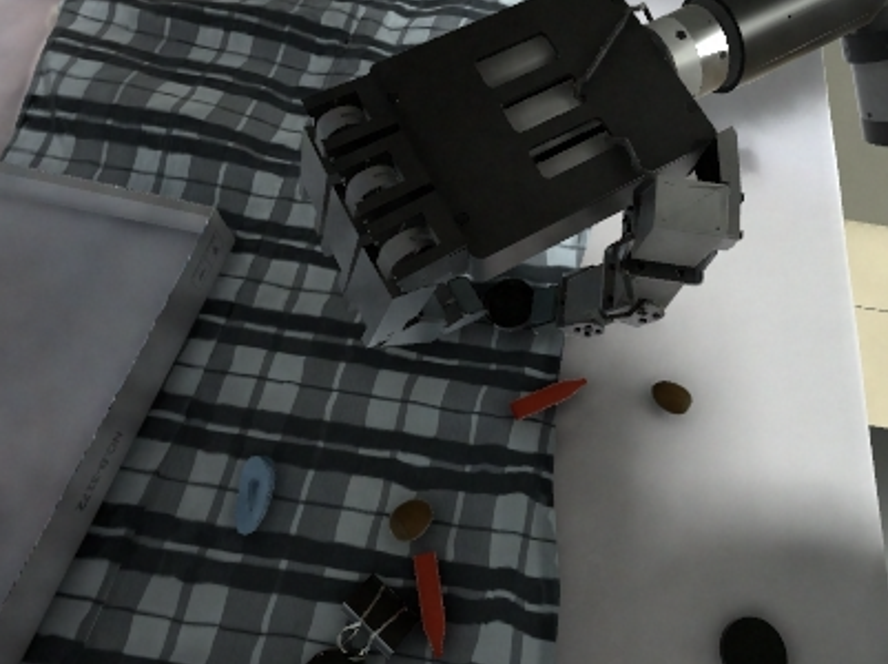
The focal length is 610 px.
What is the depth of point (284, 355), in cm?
35.6
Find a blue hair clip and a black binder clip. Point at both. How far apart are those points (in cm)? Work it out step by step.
Blue hair clip: at (255, 512), depth ≈ 31.2 cm
Black binder clip: at (377, 603), depth ≈ 29.6 cm
Offset across the image ≈ 7.6 cm
Depth offset = 31.2 - 29.6 = 1.6 cm
Distance = √(offset across the image² + depth offset²) = √(7.6² + 1.6²) = 7.8 cm
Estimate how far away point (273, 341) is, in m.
0.361
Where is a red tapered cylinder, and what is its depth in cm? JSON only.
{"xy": [426, 574], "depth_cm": 30.1}
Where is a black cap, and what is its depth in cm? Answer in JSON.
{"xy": [506, 304], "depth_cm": 38.6}
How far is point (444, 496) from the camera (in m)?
0.330
